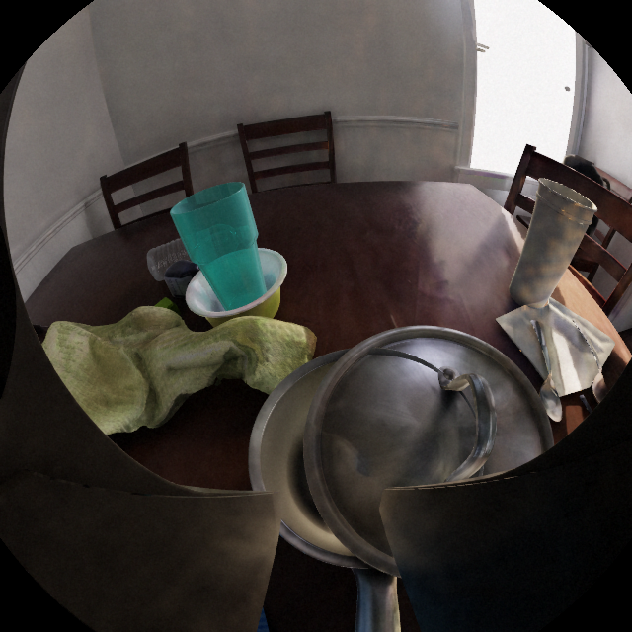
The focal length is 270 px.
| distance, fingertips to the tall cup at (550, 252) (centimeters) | 36 |
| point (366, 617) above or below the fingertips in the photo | below |
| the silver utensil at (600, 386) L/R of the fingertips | right |
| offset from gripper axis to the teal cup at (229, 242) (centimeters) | left: 9 / up: 12 |
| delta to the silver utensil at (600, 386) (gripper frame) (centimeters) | right: 37 / down: 4 / forward: 12 |
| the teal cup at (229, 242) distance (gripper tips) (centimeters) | 24 |
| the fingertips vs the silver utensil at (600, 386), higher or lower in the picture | lower |
